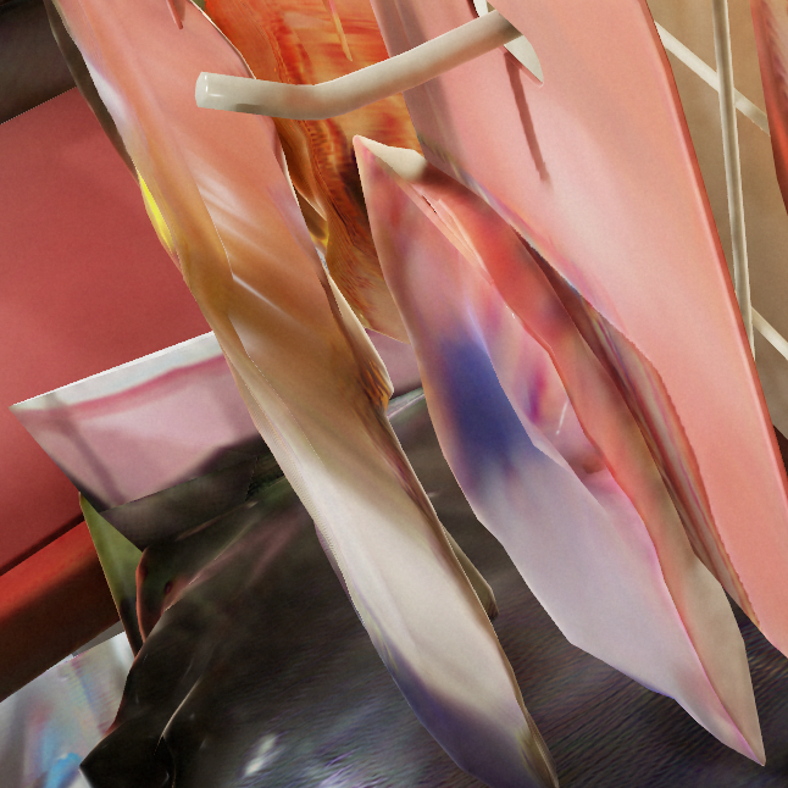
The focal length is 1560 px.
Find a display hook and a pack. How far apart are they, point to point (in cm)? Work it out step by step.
Display hook: at (353, 92), depth ~ 15.1 cm
Pack: at (315, 373), depth ~ 22.8 cm
Offset across the image ~ 2.3 cm
Depth offset = 22.8 - 15.1 = 7.7 cm
Total distance = sqrt(offset across the image**2 + depth offset**2) = sqrt(2.3**2 + 7.7**2) = 8.0 cm
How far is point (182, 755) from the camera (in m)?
0.31
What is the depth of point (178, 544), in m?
0.41
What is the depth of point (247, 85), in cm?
14.7
